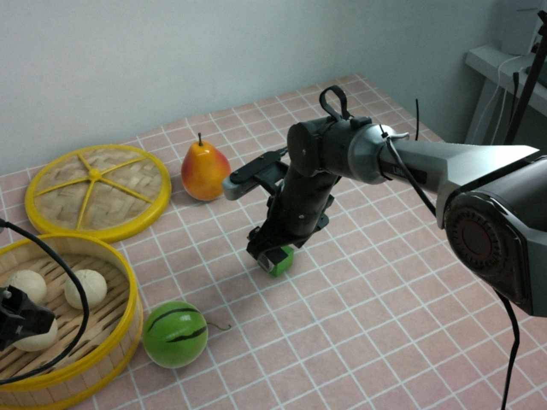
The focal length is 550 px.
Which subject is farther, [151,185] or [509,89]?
[509,89]

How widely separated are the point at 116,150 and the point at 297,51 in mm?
393

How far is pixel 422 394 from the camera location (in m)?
0.651

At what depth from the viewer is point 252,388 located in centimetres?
65.1

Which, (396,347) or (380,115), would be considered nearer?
(396,347)

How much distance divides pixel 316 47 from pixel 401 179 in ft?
2.228

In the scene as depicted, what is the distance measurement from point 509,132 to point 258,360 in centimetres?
57.8

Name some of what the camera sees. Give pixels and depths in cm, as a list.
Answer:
- green toy watermelon (163, 338): 62.1 cm
- woven steamer lid (128, 177): 87.1 cm
- orange toy pear (204, 162): 83.1 cm

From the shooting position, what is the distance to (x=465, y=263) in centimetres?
38.5

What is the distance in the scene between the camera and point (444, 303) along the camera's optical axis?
0.745m

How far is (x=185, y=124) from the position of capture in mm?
1015

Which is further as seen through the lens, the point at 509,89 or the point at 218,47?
the point at 509,89

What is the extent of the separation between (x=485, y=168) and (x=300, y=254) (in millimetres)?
438

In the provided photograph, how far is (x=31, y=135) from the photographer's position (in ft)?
2.954

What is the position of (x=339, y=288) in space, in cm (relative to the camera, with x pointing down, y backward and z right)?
(11.4, -75.7, 9.1)

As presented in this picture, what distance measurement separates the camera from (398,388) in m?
0.656

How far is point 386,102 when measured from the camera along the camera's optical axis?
1.087m

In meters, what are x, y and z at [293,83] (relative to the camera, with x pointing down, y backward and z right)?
(-0.245, -1.108, 0.041)
